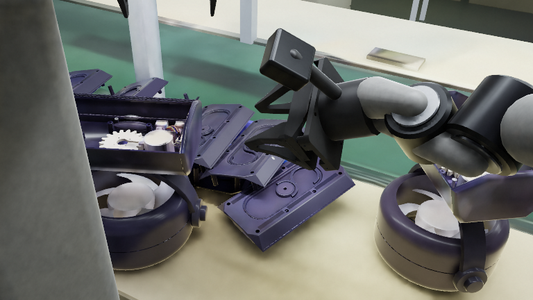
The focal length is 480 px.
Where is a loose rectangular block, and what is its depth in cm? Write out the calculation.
Position in the image: (408, 64)
Endpoints: (369, 52), (422, 64)
Apparent span = √((422 - 369)² + (64 - 52)²) = 54 px
Actual span ≈ 12.9 cm
Distance = focal length × actual span / apparent span = 480 × 12.9 / 54 = 114.7 cm
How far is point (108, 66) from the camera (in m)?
1.096
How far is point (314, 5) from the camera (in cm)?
149.1
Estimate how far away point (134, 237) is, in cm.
57.0
